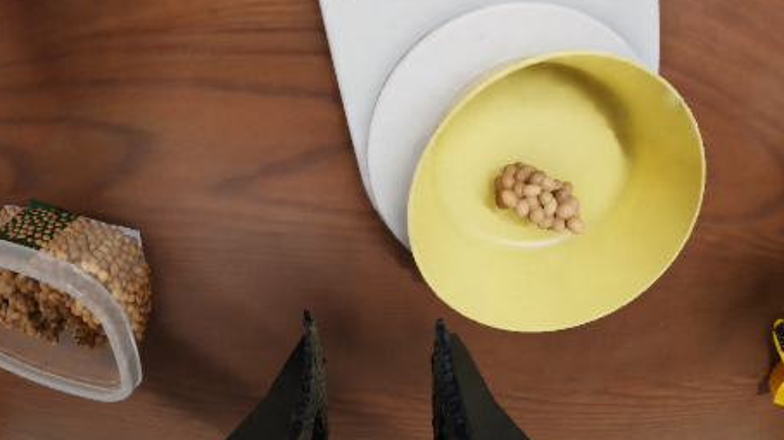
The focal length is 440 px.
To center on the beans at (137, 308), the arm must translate left.
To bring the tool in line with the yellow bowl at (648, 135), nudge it right.
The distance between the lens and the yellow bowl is 15.5cm.
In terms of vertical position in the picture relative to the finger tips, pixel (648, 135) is further up.
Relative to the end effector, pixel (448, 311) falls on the right.
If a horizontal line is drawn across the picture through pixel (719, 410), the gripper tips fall above it.
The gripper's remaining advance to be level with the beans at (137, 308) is 8.9cm.
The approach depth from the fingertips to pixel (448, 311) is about 11.8cm.
